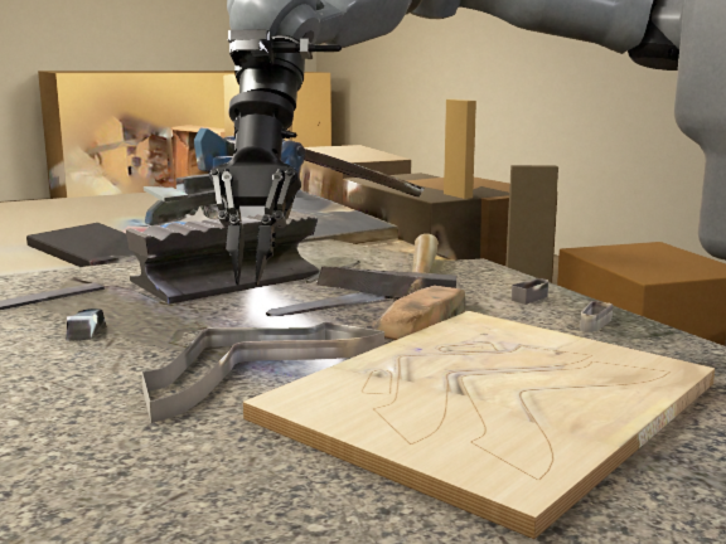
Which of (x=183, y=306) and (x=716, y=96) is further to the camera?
(x=716, y=96)

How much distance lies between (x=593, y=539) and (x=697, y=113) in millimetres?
742

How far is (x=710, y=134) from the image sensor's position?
1.07 meters

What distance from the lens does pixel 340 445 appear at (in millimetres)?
602

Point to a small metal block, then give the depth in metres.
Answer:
[92,324], 0.874 metres

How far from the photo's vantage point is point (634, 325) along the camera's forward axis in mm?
910

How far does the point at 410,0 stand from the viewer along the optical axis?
3.559ft

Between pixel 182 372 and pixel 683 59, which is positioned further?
pixel 683 59

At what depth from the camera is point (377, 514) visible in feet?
1.75

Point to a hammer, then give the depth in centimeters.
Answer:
[374, 283], 100.5 centimeters

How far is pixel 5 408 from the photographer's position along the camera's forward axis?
27.40 inches

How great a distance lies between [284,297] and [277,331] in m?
0.18

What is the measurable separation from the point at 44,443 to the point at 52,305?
384mm

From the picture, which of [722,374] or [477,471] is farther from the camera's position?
[722,374]

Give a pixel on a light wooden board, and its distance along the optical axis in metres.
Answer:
[465,384], 0.703 metres

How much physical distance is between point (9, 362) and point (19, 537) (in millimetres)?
328

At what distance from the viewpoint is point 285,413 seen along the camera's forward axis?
2.120ft

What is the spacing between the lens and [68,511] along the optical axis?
0.54m

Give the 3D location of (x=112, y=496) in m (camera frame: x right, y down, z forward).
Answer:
(-0.168, 0.151, 0.556)

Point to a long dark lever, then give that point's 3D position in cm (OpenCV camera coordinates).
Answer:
(386, 178), at (5.7, -22.8, 199.1)

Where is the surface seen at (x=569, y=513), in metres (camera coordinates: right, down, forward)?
(0.135, 0.158, 0.533)
